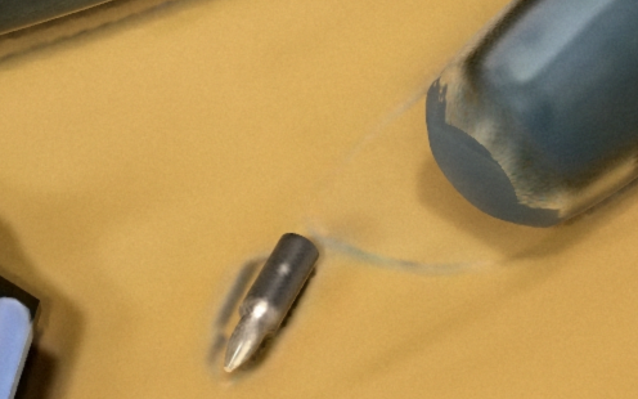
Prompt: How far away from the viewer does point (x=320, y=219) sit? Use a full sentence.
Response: Relative to the camera, point (x=320, y=219) sits at a depth of 56 centimetres.

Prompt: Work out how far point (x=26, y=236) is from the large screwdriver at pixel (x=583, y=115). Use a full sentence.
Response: The 3D distance between point (x=26, y=236) and the large screwdriver at pixel (x=583, y=115) comes to 9 centimetres.

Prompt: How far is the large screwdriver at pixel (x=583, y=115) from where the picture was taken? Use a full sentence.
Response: Seen from the camera, the large screwdriver at pixel (x=583, y=115) lies at a depth of 54 centimetres.

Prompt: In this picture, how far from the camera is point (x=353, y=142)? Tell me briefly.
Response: In camera coordinates, point (x=353, y=142) has a depth of 57 centimetres.

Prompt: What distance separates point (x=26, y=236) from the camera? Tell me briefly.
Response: The photo places point (x=26, y=236) at a depth of 57 centimetres.

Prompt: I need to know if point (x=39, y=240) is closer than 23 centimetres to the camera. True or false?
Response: False

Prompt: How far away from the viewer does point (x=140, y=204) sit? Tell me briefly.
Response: The photo places point (x=140, y=204) at a depth of 57 centimetres.

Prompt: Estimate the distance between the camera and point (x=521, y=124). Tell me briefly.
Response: The range from the camera to point (x=521, y=124) is 53 centimetres.

